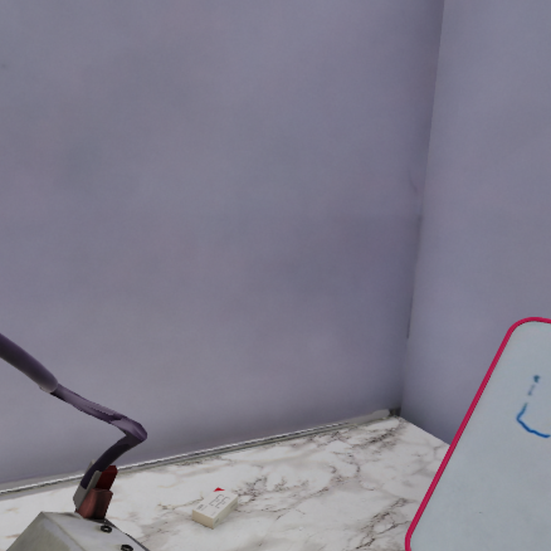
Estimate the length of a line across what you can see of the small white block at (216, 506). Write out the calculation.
Physical size ~ 5.4 cm
Edges: (198, 523), (231, 493)
Apparent size = sqrt((231 - 198)**2 + (523 - 493)**2) = 45 px
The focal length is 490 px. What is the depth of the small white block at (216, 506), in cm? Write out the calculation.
Depth = focal length * physical size / apparent size = 490 * 5.4 / 45 = 58.8 cm
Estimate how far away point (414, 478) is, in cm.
66.7
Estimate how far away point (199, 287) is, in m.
0.688
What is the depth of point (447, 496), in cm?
49.6
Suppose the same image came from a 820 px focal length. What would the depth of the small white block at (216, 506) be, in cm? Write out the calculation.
Depth = focal length * physical size / apparent size = 820 * 5.4 / 45 = 98.4 cm
